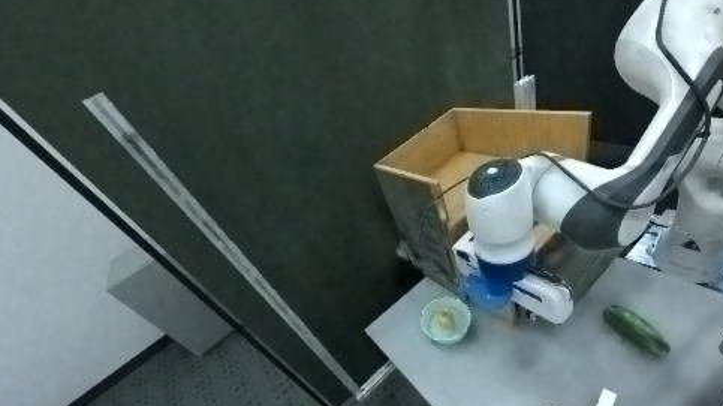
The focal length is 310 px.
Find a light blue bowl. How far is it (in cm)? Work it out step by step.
Position in the image: (433, 327)
Opposite edges: (421, 320), (469, 320)
Size in the image = 469 - 421 = 48 px
Physical size: about 12.6 cm
Depth = focal length * physical size / size in the image = 310 * 12.6 / 48 = 81.4 cm
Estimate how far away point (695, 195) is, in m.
0.67
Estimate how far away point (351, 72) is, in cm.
78.1
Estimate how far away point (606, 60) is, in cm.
129.0
